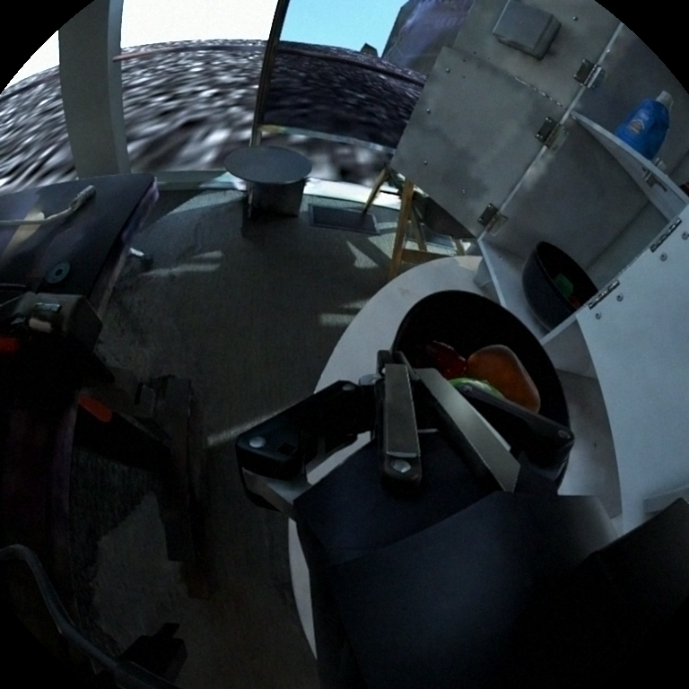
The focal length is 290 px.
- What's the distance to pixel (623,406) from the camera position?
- approx. 174 mm
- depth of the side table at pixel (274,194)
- approx. 1457 mm
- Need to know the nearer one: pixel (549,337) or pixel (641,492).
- pixel (641,492)
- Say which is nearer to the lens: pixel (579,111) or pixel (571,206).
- pixel (579,111)
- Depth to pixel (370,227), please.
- approx. 1738 mm
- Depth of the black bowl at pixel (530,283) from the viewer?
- approx. 367 mm
